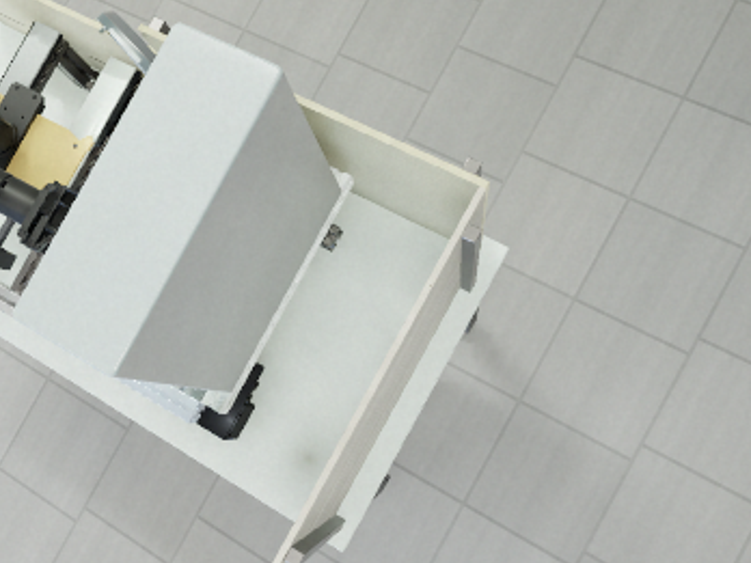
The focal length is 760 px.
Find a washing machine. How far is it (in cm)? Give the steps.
Pixel: (206, 272)
Endpoints: (108, 377), (280, 69)
Span in pixels = sqrt((280 - 108)^2 + (377 - 69)^2) = 353 px
Physical span: about 37.3 cm
Depth = focal length * physical span / span in pixels = 760 * 37.3 / 353 = 80.3 cm
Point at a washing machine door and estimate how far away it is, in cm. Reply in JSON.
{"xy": [139, 48], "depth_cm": 101.3}
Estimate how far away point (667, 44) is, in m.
2.039
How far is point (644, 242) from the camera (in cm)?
197.4
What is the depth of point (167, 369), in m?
0.927
